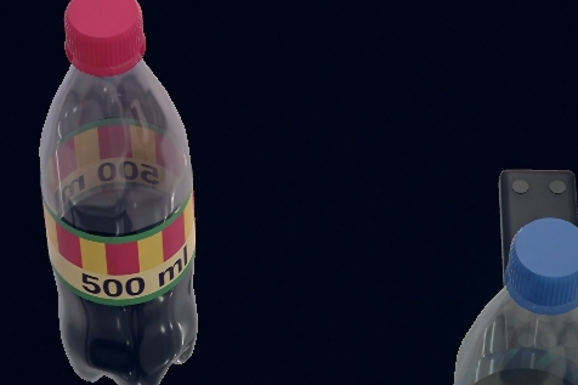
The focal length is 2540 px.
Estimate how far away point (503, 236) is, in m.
1.210
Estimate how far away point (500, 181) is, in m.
1.230
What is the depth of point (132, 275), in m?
1.071
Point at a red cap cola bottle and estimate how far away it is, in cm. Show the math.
Position in the image: (119, 321)
Edge pixels: (45, 218), (194, 204)
Apparent size = sqrt((194 - 45)**2 + (218 - 204)**2) = 150 px
Real size ~ 6.3 cm
Depth = focal length * real size / apparent size = 2540 * 6.3 / 150 = 106.7 cm
